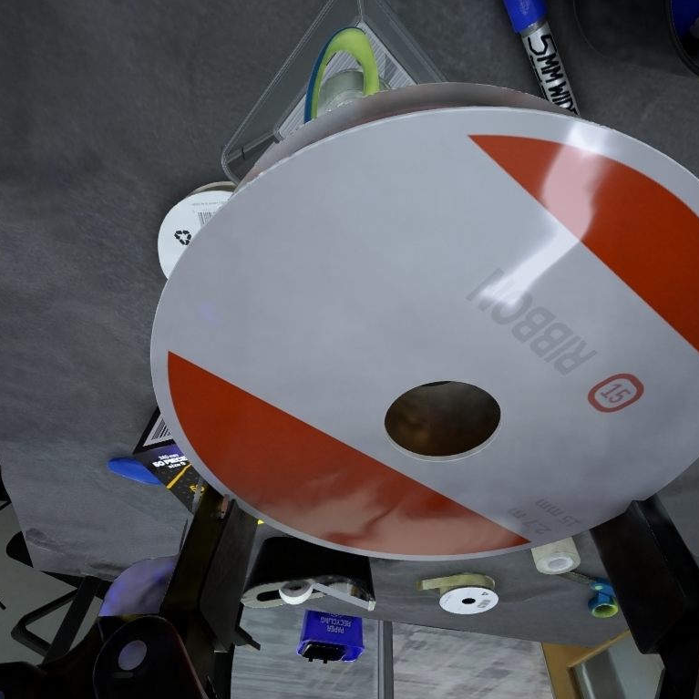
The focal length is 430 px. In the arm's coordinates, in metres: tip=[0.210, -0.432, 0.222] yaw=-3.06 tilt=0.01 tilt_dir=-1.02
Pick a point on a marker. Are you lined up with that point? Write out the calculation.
Marker: pixel (551, 66)
Spot straight below the gripper: (394, 196)
Offset right in the picture ≈ 0.083 m
Offset up in the picture ≈ 0.070 m
Picture right, in the arm's axes = (cos(yaw), sin(yaw)) = (cos(-3.06), sin(-3.06)) = (-0.997, -0.082)
Picture up, in the arm's axes = (-sin(yaw), cos(yaw)) = (0.082, -0.997)
Move = offset right × picture right + offset up × picture up = 0.083 × (-0.997, -0.082) + 0.070 × (0.082, -0.997) = (-0.077, -0.077) m
Target = tip + move = (0.210, -0.432) + (-0.077, -0.077) = (0.133, -0.509) m
Length of the move = √((-0.077)² + (-0.077)²) = 0.109 m
Lined up (within 0.02 m)? 0.109 ≥ 0.02, so no
